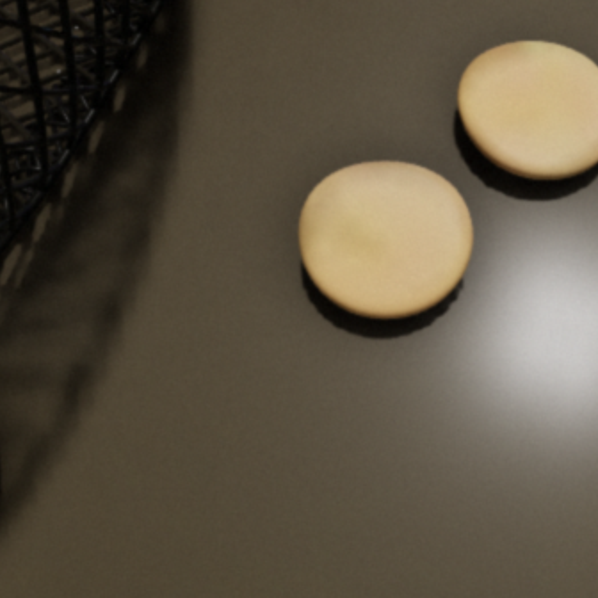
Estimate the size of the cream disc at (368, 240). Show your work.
Actual span ≈ 2.3 cm
Opposite edges: (299, 240), (472, 240)
Span in the image = 472 - 299 = 173 px
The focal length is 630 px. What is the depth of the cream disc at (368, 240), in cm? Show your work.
Distance = focal length × actual span / span in the image = 630 × 2.3 / 173 = 8.4 cm
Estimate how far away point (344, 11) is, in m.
0.100
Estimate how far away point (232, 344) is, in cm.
9.1
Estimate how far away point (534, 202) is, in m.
0.083
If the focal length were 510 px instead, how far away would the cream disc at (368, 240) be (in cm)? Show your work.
Distance = focal length × actual span / span in the image = 510 × 2.3 / 173 = 6.8 cm
